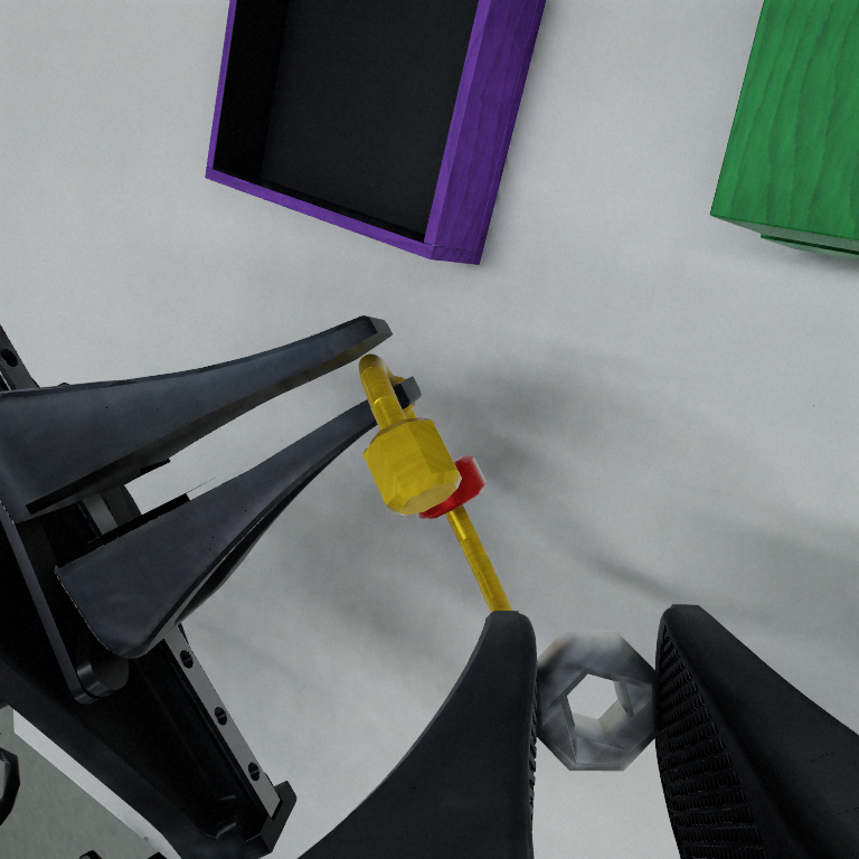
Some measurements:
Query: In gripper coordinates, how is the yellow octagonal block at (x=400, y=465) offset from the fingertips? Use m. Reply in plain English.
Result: It needs 0.030 m left, 0.023 m up and 0.021 m forward.
